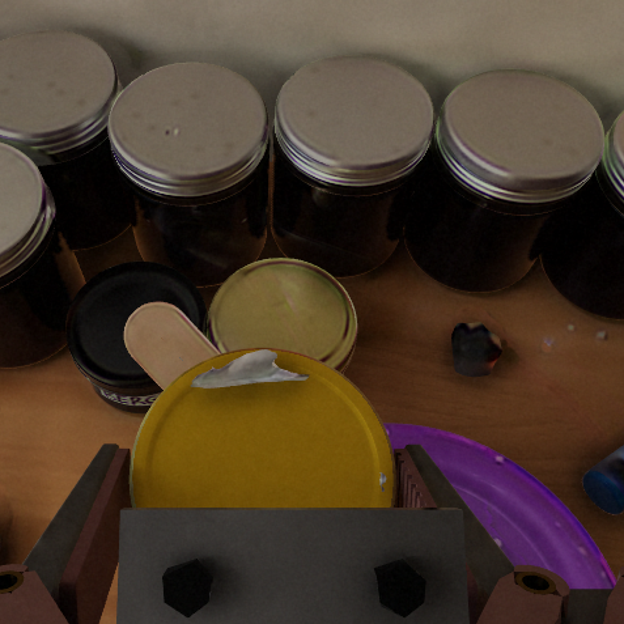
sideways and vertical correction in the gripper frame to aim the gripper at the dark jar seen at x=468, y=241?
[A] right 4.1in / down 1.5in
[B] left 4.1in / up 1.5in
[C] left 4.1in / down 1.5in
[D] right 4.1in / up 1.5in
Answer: [D]
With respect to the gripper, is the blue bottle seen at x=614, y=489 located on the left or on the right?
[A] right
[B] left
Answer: [A]
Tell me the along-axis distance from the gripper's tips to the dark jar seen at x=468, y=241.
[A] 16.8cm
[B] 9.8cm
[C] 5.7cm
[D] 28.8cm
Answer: [A]
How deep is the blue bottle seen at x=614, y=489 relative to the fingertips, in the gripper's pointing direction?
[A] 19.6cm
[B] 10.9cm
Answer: [B]
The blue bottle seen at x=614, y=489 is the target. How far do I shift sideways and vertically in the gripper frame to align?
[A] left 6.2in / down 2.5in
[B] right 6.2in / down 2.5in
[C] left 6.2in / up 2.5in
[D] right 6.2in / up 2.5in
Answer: [B]
